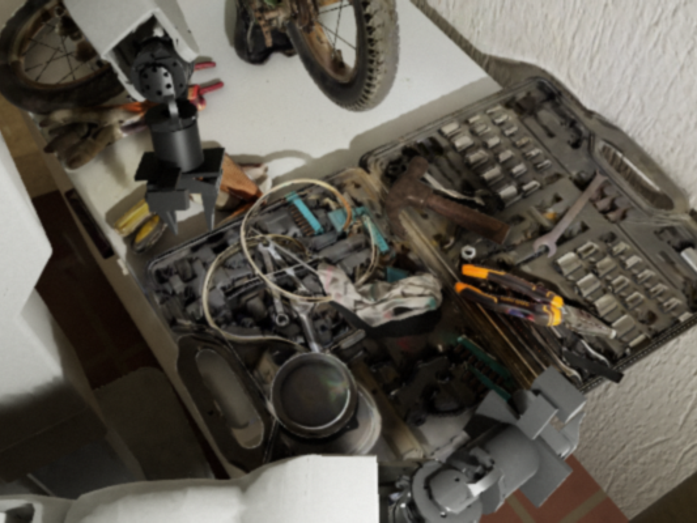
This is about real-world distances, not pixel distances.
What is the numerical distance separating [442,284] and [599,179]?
0.297 metres

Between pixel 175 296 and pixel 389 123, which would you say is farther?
pixel 389 123

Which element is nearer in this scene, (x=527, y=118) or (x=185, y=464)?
(x=527, y=118)

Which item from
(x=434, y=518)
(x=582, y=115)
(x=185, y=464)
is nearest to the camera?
(x=434, y=518)

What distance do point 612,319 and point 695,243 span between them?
182 millimetres

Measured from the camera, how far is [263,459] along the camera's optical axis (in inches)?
36.50

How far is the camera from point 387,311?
0.991m

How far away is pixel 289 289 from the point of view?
1.069 m

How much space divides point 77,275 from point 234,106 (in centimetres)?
108.7

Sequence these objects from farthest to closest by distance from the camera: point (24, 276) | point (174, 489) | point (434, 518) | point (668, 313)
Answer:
point (668, 313)
point (24, 276)
point (174, 489)
point (434, 518)

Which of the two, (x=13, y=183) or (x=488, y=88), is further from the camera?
(x=488, y=88)

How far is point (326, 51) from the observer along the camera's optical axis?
1.107 metres

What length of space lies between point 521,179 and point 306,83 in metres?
0.390

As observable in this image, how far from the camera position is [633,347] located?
1004 mm

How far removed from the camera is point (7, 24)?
1.288m

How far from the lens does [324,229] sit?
43.91 inches

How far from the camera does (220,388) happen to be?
1.011m

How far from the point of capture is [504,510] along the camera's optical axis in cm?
183.5

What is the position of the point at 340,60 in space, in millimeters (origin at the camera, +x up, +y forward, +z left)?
(271, 1060, 11)

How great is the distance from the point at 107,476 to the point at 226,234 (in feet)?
1.682

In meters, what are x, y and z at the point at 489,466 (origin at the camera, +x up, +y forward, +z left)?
(-0.177, 0.679, -0.122)

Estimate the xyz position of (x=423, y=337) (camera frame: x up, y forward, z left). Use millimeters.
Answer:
(-99, 1021, -97)

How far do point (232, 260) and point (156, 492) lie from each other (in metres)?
0.440
